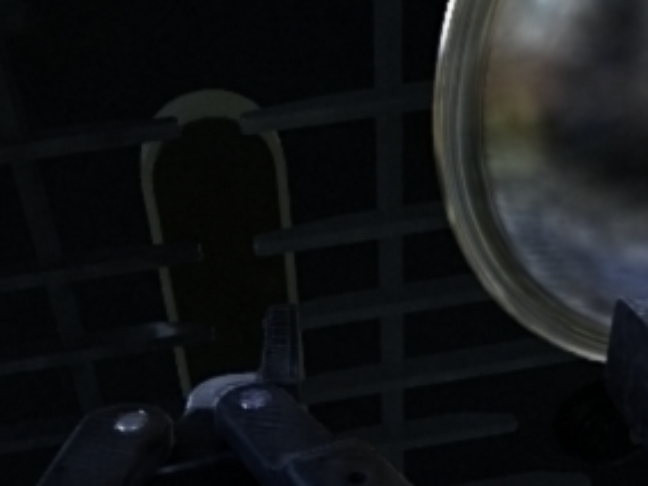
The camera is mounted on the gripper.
Input: How far apart are the surface at 573,217 and the surface at 443,69 in real space, point to point in inches? Reply in plain English.
Output: The distance of the surface at 573,217 from the surface at 443,69 is about 2.9 inches.
Input: Do you think the surface at 443,69 or the surface at 322,320 is closer to the camera? Reply in plain English.
Output: Checking the surface at 443,69 against the surface at 322,320, the one with less depth is the surface at 443,69.
Input: Is it the surface at 206,213 or the surface at 402,446 that's closer to the camera? Reply in plain English.
Output: Between the surface at 206,213 and the surface at 402,446, the one closer to the camera is the surface at 206,213.
